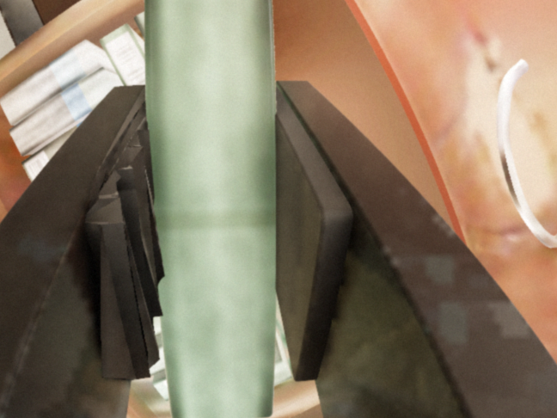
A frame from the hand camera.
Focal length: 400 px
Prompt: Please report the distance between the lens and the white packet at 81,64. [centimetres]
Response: 20.7

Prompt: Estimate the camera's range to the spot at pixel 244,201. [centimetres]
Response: 6.2

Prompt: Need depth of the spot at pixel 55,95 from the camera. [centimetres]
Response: 20.9

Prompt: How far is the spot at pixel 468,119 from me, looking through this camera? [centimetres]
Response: 15.9

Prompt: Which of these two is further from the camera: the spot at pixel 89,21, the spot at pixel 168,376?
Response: spot at pixel 89,21

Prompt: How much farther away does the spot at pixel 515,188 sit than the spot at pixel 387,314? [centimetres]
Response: 8.5

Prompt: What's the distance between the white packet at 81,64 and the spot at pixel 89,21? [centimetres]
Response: 2.7

